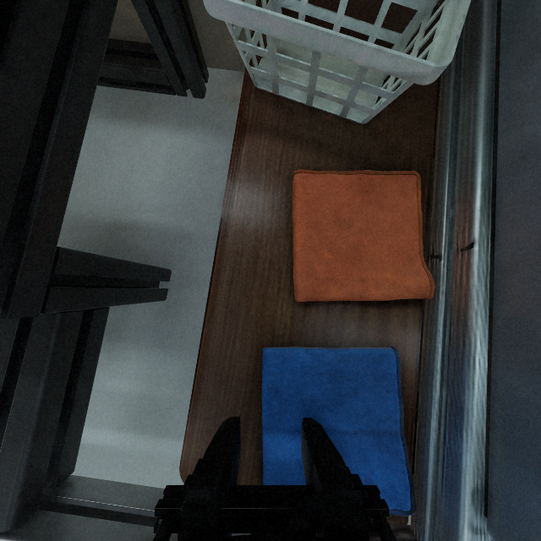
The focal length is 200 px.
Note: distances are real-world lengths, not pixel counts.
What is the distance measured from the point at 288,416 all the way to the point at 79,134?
22.4cm

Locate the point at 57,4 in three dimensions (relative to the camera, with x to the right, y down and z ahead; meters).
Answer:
(-0.106, -0.132, 0.098)

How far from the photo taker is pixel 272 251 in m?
0.161

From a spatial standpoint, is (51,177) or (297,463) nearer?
(51,177)

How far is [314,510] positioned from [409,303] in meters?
0.140

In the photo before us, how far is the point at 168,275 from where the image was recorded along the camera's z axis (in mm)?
239

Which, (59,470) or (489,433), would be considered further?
(59,470)

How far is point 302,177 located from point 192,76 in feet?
0.713

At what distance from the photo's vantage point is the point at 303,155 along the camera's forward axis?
0.553 feet

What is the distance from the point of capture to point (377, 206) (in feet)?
0.518

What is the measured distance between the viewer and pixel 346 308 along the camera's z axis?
15.6 cm

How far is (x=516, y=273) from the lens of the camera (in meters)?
0.108

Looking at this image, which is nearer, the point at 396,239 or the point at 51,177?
the point at 51,177

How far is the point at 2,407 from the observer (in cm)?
11.8

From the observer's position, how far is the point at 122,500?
13.4cm

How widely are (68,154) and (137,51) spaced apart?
0.809 ft

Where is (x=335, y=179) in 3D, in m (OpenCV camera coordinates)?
(0.051, -0.072, 0.156)
